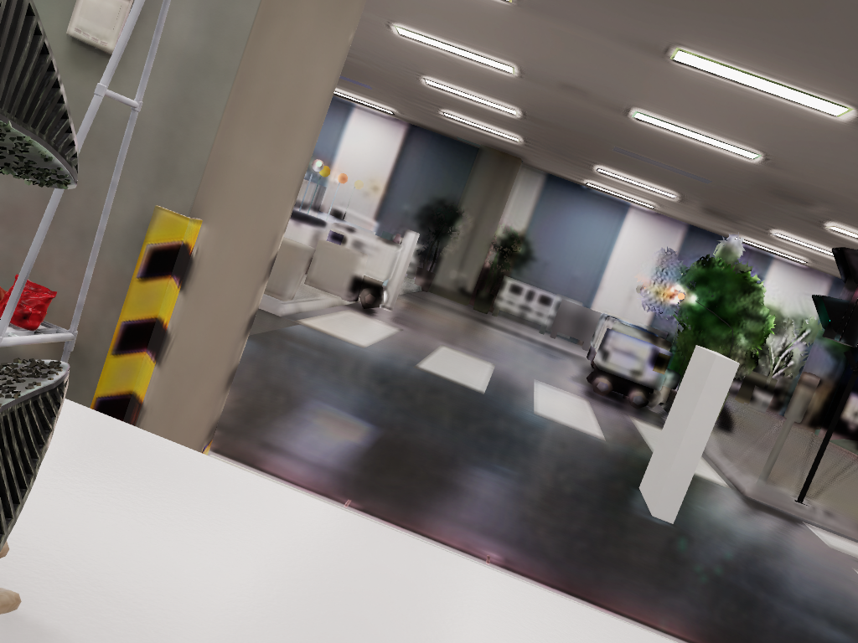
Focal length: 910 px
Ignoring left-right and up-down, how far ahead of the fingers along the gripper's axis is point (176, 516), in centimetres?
Roughly 23 centimetres

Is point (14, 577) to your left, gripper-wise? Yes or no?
Yes

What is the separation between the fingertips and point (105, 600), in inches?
Roughly 7 inches

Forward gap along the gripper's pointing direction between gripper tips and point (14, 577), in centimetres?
Roughly 12 centimetres

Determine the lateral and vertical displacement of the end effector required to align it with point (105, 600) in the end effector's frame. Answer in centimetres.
Left by 4 centimetres, down by 12 centimetres

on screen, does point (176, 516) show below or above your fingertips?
Below

